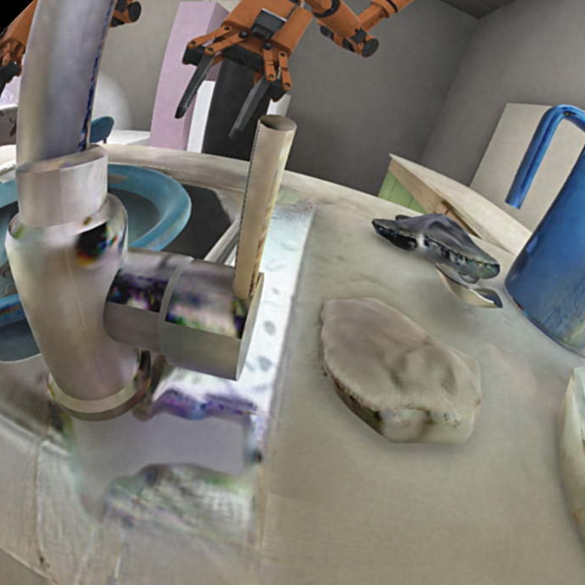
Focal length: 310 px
The black cloth at x=414, y=232 is how far from the camera? A rough figure will do.
12 inches
Of the surface at x=547, y=262 and the surface at x=212, y=544, is the latter farther from the camera? Return a boolean.
false
How far from the camera would you say the surface at x=232, y=505 is? A rough figure will do.
3 inches
In this picture, how far from the camera is the steel tap at x=82, y=241? A rough figure will do.
3 inches
Need the farther of the tall curved spout at x=62, y=122 and the surface at x=255, y=512 from the camera.
the surface at x=255, y=512
